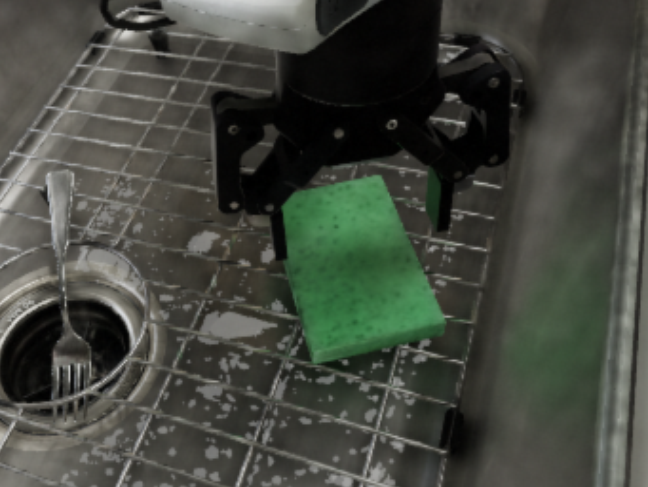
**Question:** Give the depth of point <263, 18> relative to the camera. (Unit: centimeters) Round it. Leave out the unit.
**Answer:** 24

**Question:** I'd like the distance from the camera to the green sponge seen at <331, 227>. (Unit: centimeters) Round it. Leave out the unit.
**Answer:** 46

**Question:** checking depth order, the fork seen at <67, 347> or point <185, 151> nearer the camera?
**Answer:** fork seen at <67, 347>

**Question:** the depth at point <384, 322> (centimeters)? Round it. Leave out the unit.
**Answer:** 42

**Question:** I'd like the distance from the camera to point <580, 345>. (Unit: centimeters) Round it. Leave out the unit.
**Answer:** 23

